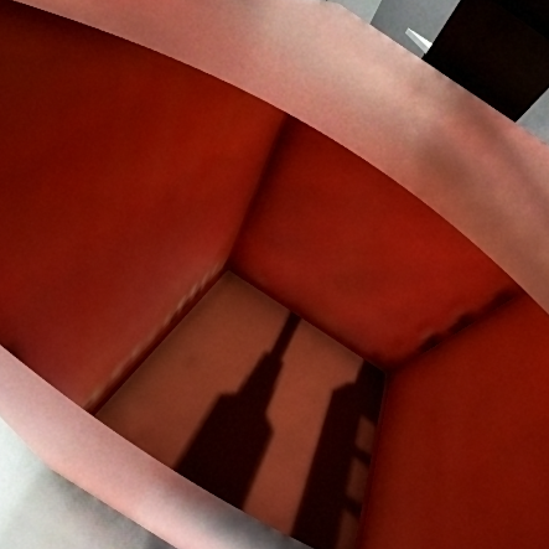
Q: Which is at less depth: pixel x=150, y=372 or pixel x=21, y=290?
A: Pixel x=21, y=290
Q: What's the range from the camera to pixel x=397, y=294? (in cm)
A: 8.7 centimetres
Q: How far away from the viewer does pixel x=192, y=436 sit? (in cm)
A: 6.2 centimetres
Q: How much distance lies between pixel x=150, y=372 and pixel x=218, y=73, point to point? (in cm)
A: 6.8 centimetres
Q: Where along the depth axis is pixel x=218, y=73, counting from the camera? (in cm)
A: 1.6 centimetres
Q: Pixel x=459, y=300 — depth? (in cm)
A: 8.1 centimetres
